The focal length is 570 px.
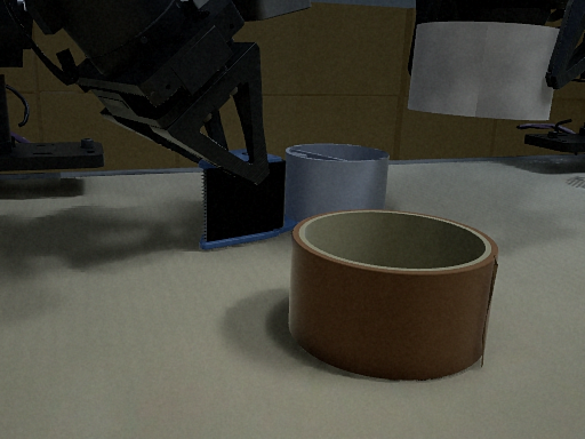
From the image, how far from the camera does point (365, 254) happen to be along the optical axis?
287mm

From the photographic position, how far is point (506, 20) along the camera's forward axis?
38.4cm

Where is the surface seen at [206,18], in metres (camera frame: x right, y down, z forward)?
(-0.042, -0.097, 0.276)

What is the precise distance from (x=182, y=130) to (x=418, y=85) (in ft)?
0.451

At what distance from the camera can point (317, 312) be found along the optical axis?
224mm

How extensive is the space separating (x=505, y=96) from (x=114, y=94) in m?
0.202

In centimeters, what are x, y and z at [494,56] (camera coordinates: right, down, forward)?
(10.4, -8.4, 29.5)

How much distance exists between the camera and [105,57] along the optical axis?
0.283 m

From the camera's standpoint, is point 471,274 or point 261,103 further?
point 261,103

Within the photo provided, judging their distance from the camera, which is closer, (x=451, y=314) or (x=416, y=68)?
(x=451, y=314)

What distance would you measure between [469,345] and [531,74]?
15.8cm

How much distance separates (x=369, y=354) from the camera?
0.704 ft

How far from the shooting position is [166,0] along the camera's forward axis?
0.282 meters

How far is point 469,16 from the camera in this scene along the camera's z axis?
0.399 meters

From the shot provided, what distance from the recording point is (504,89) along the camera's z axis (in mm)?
299

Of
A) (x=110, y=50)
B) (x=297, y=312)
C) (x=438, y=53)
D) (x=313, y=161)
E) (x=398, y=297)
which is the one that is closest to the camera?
(x=398, y=297)

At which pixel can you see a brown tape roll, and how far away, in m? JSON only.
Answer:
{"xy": [366, 282], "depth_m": 0.208}

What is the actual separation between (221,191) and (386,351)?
0.543 feet
